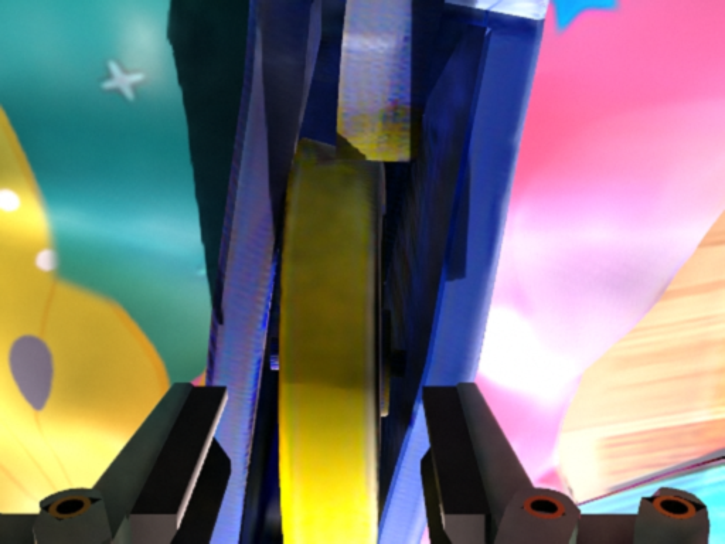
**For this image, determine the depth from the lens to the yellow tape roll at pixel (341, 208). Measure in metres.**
Approx. 0.172 m

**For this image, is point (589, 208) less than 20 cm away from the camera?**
No

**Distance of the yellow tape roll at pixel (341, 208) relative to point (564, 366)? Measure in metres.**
Approx. 0.149 m

